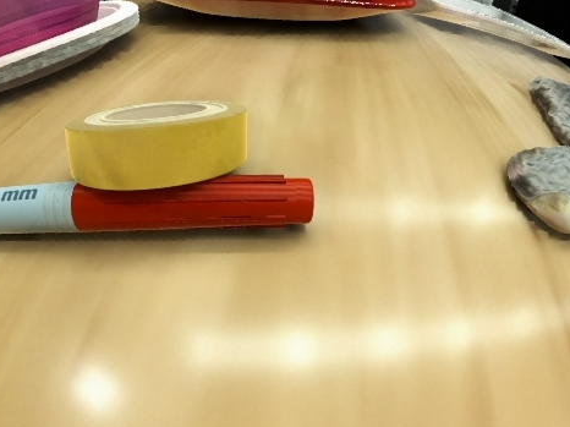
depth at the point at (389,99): 0.147 m
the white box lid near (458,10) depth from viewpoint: 0.293 m
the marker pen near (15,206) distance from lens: 0.068 m
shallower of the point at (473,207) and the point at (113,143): the point at (113,143)
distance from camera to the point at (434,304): 0.071 m
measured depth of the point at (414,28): 0.287 m
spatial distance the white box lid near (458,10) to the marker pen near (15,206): 0.383 m
